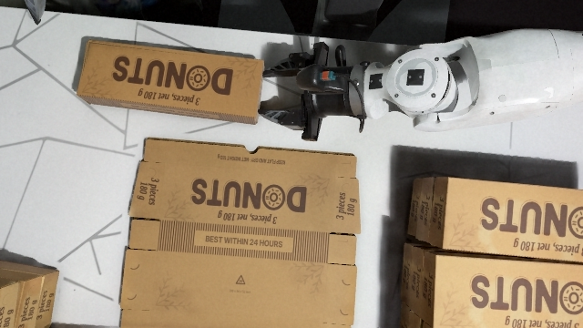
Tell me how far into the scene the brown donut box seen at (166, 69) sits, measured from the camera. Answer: 660 millimeters
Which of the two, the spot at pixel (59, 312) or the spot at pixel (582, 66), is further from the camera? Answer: The spot at pixel (59, 312)
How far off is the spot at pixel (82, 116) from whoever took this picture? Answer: 700 millimeters
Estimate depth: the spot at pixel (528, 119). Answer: 721 millimeters
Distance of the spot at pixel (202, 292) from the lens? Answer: 671 millimeters
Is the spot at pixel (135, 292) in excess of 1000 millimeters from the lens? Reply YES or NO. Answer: NO
